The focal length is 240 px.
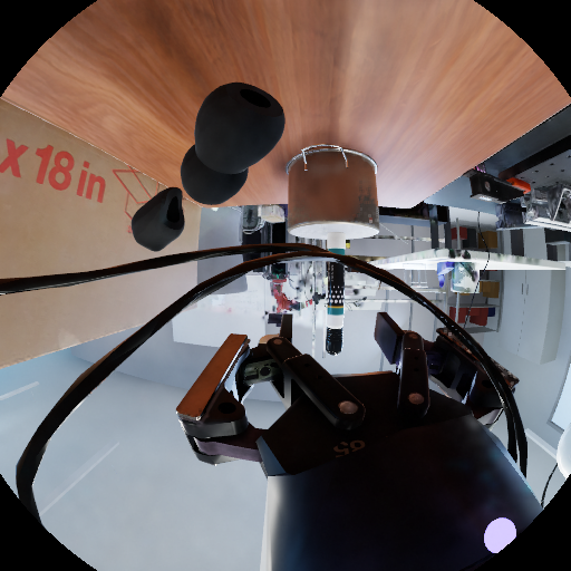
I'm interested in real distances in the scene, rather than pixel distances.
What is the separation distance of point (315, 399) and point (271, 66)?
156 mm

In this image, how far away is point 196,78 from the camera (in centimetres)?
8.8

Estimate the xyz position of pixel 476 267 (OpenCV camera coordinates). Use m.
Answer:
(0.647, -0.062, 0.612)

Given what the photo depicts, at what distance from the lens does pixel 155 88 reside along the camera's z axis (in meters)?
0.088

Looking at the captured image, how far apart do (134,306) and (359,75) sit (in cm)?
28.2

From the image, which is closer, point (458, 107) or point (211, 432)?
point (211, 432)

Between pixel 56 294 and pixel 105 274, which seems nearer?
pixel 105 274

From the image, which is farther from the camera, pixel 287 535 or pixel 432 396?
pixel 432 396

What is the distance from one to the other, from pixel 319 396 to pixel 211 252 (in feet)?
0.198

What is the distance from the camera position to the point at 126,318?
208 mm

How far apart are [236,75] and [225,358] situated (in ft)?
0.481

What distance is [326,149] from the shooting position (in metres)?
0.175

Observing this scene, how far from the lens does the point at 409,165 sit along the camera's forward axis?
189 mm

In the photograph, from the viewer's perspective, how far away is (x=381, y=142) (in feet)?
0.514

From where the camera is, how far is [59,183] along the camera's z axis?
0.359 feet

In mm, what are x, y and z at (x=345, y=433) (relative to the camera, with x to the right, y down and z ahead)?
(19, 47, 63)

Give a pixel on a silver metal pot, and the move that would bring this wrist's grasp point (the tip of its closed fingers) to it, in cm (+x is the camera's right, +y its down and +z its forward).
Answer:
[321, 177], offset (-0.5, -11.6, 1.0)

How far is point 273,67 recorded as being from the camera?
8.6cm
